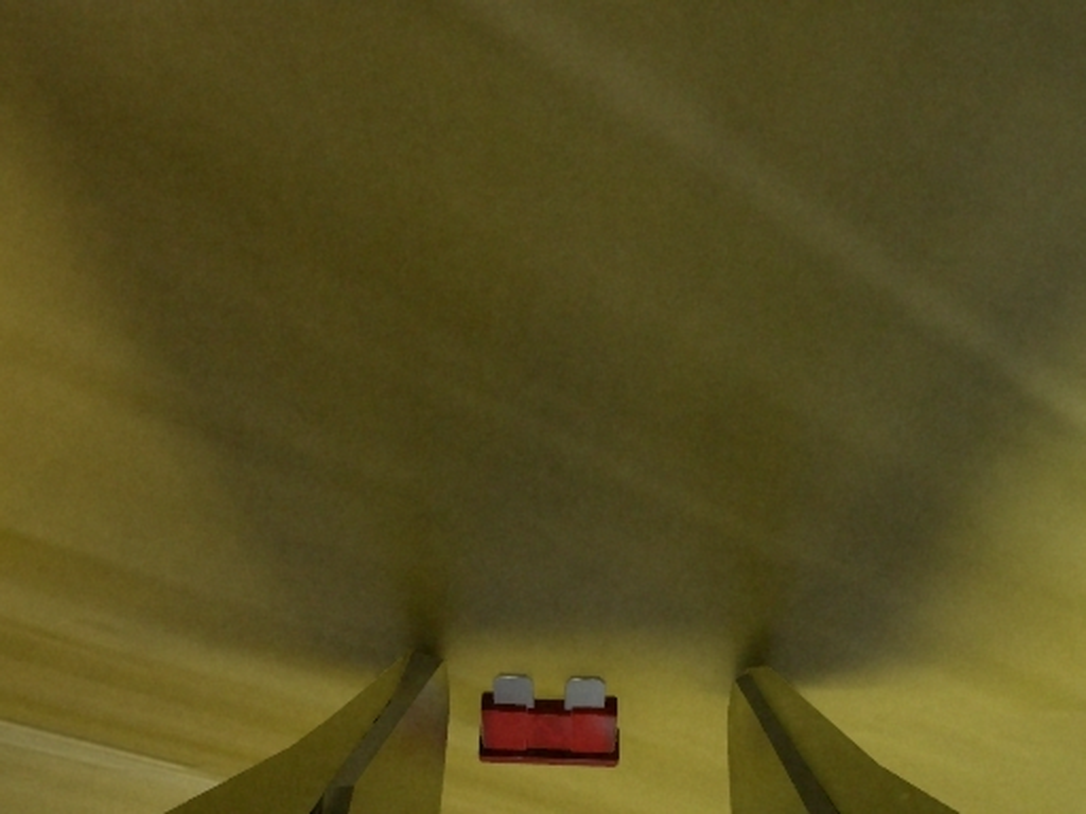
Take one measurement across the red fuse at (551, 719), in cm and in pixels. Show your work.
Physical size ≈ 1.8 cm
Edge pixels: (481, 716), (617, 723)
Apparent size = √((617 − 481)² + (723 − 716)²) = 136 px
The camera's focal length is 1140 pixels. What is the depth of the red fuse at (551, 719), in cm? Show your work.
Depth = focal length × physical size ÷ apparent size = 1140 × 1.8 ÷ 136 = 15.1 cm
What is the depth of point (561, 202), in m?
0.080
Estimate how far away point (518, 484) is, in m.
0.110
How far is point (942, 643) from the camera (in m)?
0.134
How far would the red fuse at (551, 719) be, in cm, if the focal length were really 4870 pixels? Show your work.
Depth = focal length × physical size ÷ apparent size = 4870 × 1.8 ÷ 136 = 64.5 cm
